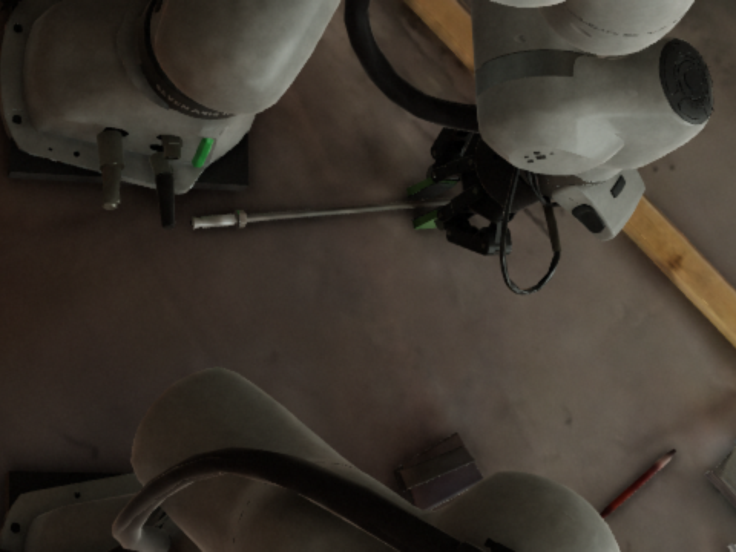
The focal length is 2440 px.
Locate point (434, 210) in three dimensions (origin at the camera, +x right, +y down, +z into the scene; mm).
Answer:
(58, -56, 2109)

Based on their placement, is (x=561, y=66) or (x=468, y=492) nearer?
(x=468, y=492)

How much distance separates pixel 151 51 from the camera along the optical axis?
1938mm

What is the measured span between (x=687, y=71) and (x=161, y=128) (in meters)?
0.433

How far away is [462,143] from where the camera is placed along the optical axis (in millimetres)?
2109

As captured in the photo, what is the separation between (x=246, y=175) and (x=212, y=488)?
1.805ft

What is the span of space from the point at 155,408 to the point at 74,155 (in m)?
0.441

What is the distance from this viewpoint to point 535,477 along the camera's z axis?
1.371 m

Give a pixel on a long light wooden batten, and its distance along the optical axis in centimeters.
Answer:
(698, 278), 219.4 centimeters

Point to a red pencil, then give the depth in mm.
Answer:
(624,496), 2137 mm

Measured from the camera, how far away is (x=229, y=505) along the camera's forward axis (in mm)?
1550

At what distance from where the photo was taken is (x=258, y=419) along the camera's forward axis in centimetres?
161.2

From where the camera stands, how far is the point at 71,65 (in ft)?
6.509

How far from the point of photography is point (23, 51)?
6.704 feet

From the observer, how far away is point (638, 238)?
86.32 inches

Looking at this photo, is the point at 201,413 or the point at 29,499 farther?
the point at 29,499

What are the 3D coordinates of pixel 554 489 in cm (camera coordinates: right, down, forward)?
(10.4, 11.9, 136.1)

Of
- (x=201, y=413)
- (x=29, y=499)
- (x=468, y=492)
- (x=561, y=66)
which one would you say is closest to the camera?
(x=468, y=492)

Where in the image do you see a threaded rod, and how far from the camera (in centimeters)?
(215, 220), 207.2 centimeters

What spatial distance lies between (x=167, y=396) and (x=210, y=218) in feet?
1.425
